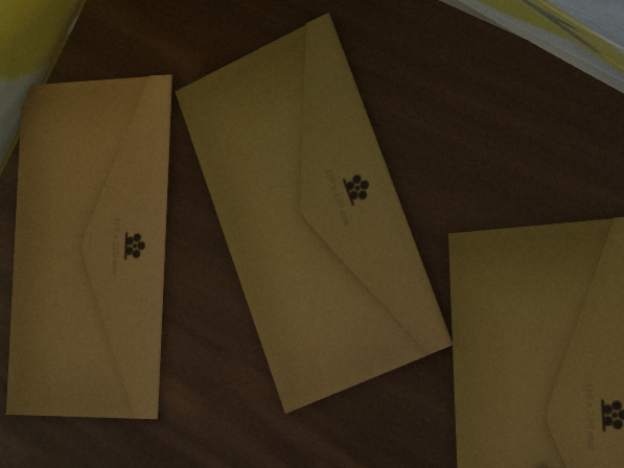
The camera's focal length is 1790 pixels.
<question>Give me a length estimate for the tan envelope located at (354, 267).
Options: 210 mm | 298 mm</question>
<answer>210 mm</answer>
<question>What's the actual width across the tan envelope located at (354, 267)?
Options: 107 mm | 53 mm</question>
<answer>107 mm</answer>
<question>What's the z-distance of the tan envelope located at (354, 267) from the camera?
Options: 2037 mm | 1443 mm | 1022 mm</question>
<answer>1022 mm</answer>
